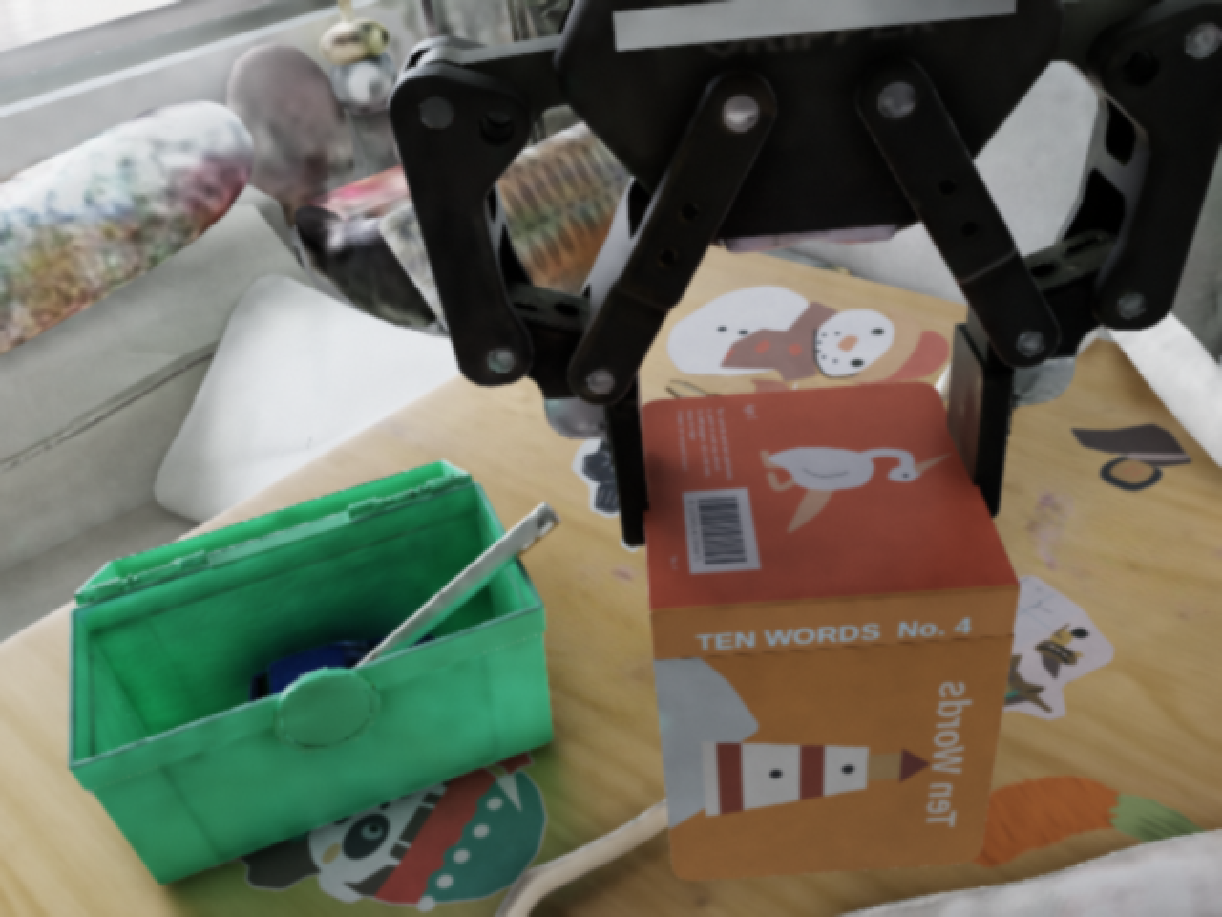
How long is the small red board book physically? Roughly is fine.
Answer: 11 cm, roughly.
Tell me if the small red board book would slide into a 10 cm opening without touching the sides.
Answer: yes
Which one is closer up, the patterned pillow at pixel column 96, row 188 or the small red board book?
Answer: Closer: the small red board book
